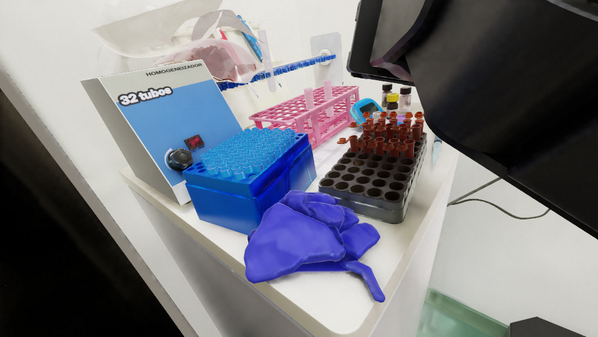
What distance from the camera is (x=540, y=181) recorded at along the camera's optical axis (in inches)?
3.92

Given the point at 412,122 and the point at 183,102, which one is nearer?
the point at 183,102

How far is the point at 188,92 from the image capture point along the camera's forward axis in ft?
1.011

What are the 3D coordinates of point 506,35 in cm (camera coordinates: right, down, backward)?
(7.7, -4.9, -8.3)

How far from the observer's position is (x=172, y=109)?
290 millimetres

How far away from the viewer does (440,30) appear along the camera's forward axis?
119 millimetres

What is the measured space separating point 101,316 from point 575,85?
2.604 ft

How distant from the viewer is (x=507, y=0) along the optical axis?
0.082 m

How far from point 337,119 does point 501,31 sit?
1.197ft

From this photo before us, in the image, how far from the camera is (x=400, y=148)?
0.263 meters

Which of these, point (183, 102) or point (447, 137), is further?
point (183, 102)

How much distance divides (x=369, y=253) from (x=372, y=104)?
33.8 cm

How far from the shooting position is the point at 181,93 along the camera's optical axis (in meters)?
0.302

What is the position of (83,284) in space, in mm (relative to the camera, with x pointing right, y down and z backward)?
(-458, 245, -480)

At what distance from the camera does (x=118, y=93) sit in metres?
0.257

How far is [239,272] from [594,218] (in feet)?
0.799

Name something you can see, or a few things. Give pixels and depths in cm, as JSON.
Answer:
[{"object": "translucent bag", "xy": [135, 38], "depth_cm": 32.5}, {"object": "purple gloves", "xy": [292, 232], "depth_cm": 19.0}]

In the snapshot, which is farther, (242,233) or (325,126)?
(325,126)
